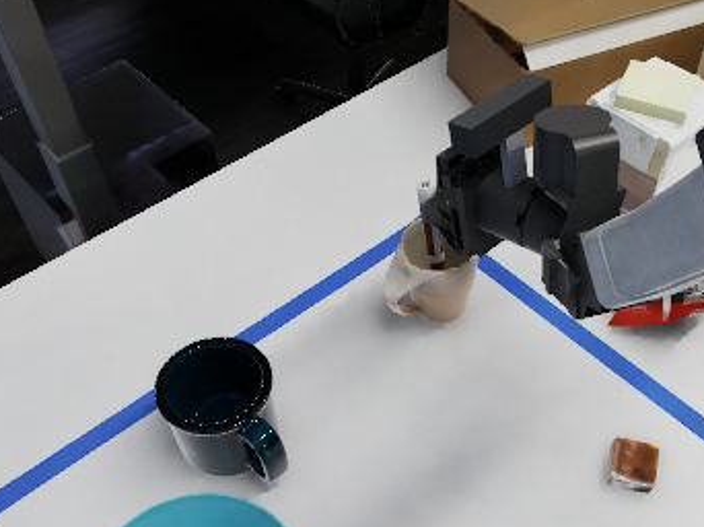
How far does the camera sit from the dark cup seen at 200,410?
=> Estimated at 0.795 m.
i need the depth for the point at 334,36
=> That's 1.696 m.
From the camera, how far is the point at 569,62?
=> The point at 569,62 sits about 0.987 m away.
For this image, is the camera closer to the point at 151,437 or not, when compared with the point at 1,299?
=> Yes
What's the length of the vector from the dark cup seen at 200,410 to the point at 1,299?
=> Close to 0.291 m.
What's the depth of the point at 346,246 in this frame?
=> I'd say 0.957 m.
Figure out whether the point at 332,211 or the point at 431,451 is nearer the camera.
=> It looks like the point at 431,451 is nearer.
